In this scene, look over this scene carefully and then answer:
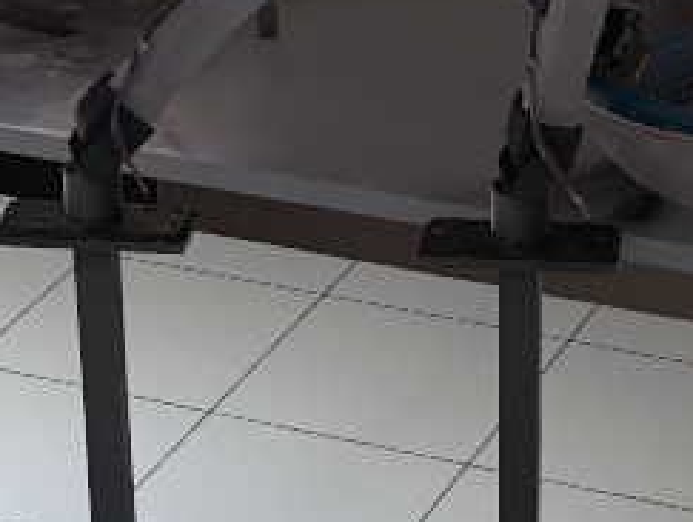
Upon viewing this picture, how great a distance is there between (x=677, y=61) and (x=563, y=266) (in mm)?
474

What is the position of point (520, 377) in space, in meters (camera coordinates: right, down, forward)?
(0.187, 0.126, 3.656)

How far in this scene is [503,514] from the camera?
147.06 inches

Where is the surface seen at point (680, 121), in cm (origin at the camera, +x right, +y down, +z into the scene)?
(35.4, -14.8, 361.5)

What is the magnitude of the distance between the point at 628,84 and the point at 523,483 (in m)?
0.459

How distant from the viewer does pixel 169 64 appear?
11.754 feet

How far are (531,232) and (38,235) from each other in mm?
530

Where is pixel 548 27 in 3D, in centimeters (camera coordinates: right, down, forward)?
(20.8, -24.0, 349.5)

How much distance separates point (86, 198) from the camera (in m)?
3.622

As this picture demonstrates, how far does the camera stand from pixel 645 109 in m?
3.647

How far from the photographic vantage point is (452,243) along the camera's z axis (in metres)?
3.588

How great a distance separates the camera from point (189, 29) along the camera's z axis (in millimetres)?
3571

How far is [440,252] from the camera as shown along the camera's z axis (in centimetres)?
358.7

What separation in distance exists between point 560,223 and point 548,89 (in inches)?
7.18

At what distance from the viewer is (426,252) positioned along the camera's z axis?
141.48 inches

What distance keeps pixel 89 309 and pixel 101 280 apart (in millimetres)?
38

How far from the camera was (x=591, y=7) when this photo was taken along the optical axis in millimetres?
3476

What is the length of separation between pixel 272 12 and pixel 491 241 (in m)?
0.662
